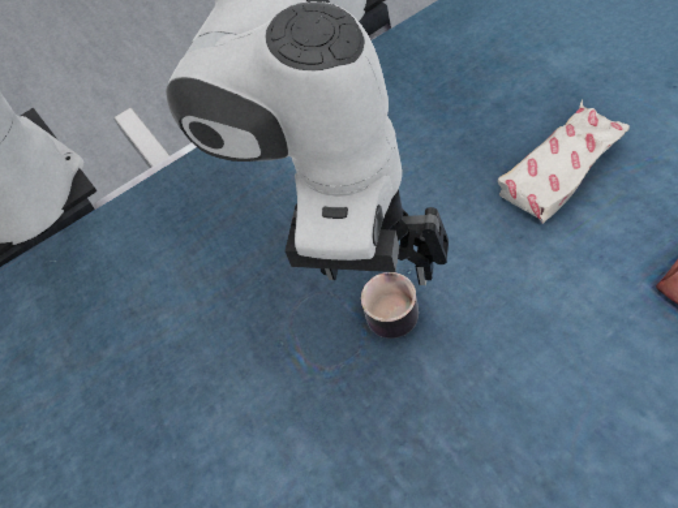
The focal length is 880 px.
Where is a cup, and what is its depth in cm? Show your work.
Location: (399, 309)
Edges: (380, 273), (401, 335)
Span in the image = √((401 − 380)² + (335 − 273)²) = 65 px
Actual span ≈ 6.7 cm
Depth = focal length × actual span ÷ span in the image = 880 × 6.7 ÷ 65 = 90.7 cm
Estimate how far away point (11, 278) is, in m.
1.069
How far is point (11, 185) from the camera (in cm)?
105.6
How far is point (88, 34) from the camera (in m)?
2.553
